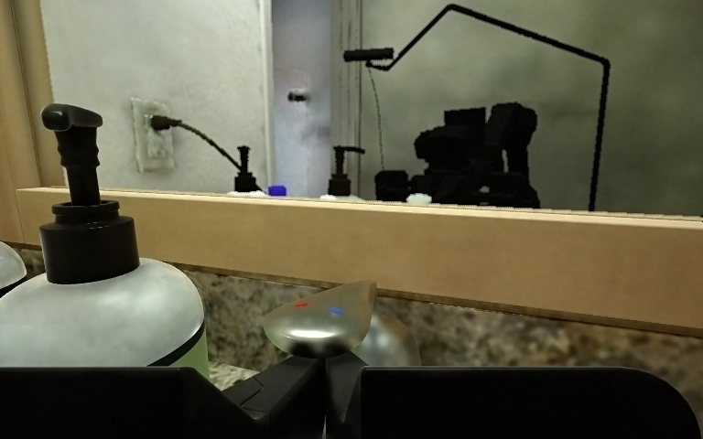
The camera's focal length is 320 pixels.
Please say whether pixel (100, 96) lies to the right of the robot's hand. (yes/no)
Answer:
no
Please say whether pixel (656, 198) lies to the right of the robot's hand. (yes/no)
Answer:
yes
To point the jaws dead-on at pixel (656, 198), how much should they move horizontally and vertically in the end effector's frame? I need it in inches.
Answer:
The gripper should go 6.9 inches to the right and 2.1 inches up.
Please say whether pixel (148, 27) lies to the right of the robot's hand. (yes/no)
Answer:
no
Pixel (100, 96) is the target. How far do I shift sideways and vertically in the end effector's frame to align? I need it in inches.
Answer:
To center pixel (100, 96) on the tool axis, the gripper moves 8.3 inches to the left and 5.9 inches up.
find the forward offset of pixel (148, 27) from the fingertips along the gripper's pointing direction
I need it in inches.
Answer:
Looks like 6.2 inches.
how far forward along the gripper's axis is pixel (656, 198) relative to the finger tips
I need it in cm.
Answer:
Pixel (656, 198) is 8.1 centimetres ahead.
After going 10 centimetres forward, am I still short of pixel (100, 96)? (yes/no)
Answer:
yes
